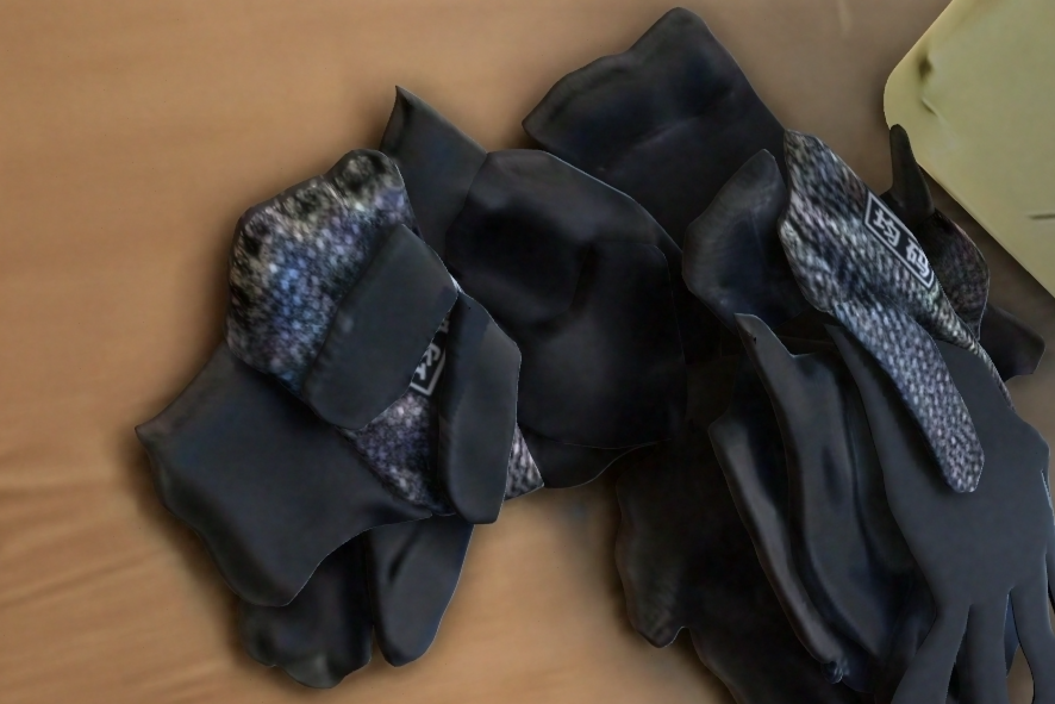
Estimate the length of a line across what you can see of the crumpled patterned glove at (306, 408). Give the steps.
Physical span ≈ 12.4 cm
Edges: (162, 506), (471, 297)
Span in the image = √((471 - 162)² + (506 - 297)²) = 373 px
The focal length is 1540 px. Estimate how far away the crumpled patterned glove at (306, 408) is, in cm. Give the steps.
Depth = focal length · physical span / span in the image = 1540 · 12.4 / 373 = 51.2 cm
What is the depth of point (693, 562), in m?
0.56
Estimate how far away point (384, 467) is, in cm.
52.0
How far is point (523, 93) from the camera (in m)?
0.59
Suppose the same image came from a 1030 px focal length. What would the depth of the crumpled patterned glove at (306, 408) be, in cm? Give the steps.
Depth = focal length · physical span / span in the image = 1030 · 12.4 / 373 = 34.2 cm
